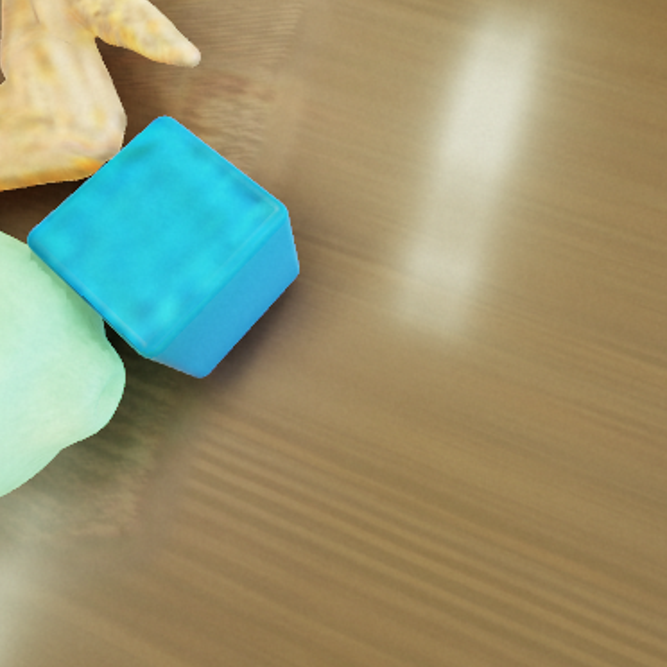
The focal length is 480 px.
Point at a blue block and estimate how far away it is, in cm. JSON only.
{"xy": [217, 250], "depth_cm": 7.0}
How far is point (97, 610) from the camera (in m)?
0.082
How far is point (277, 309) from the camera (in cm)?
9.8
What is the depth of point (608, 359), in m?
0.094
